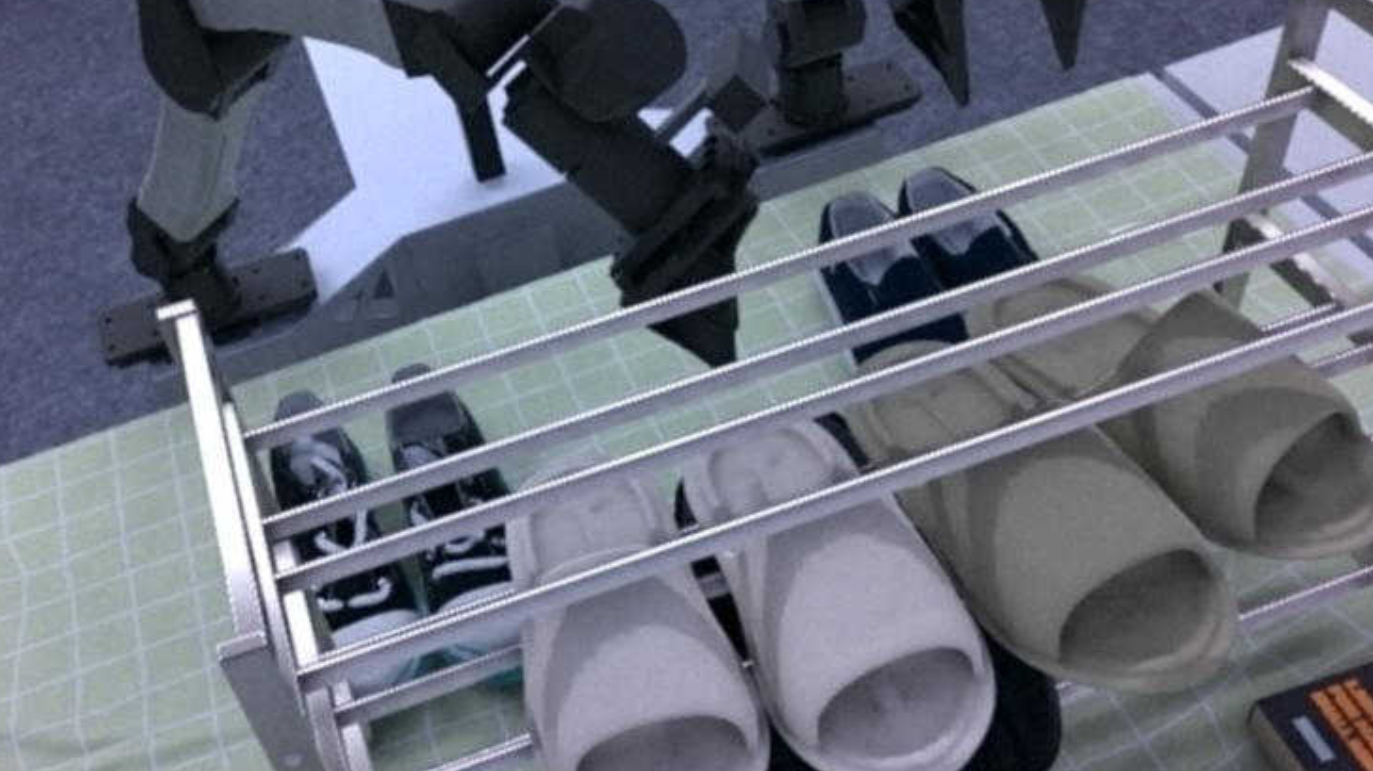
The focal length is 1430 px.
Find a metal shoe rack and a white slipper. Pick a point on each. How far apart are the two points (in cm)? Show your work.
Metal shoe rack: pixel (274, 683), depth: about 57.1 cm
White slipper: pixel (862, 617), depth: about 67.4 cm
Difference in the image plane: about 25.6 cm
Depth difference = 67.4 - 57.1 = 10.3 cm
Total distance = sqrt(difference in the image plane^2 + depth difference^2) = sqrt(25.6^2 + 10.3^2) = 27.6 cm
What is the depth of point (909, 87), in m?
1.363
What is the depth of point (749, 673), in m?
0.725
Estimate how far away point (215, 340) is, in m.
1.285
